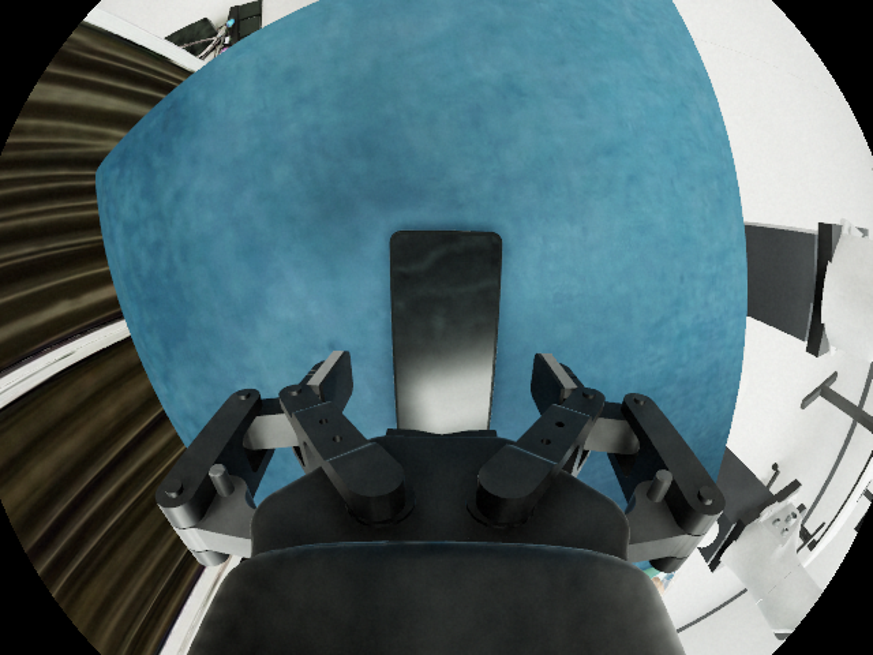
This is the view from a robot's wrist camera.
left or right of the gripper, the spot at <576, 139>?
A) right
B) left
A)
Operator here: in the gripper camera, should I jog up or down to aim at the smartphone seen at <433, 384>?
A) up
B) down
B)
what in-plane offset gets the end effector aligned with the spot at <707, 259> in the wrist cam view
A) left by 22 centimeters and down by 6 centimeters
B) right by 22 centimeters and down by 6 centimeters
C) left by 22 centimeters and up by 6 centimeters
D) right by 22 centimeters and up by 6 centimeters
D)
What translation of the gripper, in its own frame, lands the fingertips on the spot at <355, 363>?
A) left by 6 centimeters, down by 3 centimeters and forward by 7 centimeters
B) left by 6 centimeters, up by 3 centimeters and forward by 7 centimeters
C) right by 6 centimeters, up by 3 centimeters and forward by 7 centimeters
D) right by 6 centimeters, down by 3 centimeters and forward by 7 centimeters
A)
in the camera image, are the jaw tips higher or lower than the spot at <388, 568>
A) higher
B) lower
A)
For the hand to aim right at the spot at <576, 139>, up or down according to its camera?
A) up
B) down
A)
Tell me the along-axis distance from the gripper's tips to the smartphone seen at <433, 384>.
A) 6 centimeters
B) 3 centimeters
A)
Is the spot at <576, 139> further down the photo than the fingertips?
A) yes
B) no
B)
